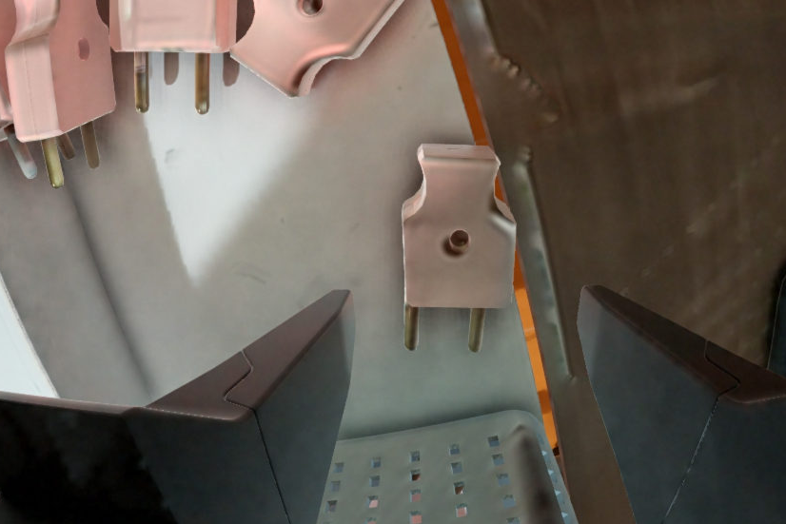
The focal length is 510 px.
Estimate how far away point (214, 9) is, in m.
0.101
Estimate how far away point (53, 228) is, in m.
0.128
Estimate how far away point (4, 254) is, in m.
0.106
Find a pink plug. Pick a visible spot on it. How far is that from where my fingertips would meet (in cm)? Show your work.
Where the fingertips would meet: pixel (468, 310), depth ≈ 10.9 cm
Pink plug: pixel (440, 238), depth ≈ 12.8 cm
Ahead = object depth - fingertip depth = 12.8 - 10.9 = 1.9 cm
Right of the fingertips ≈ -0.5 cm
Down from the fingertips ≈ -1.8 cm
Distance = √(ahead² + right² + down²) = √(1.9² + (-0.5)² + (-1.8)²) = 2.7 cm
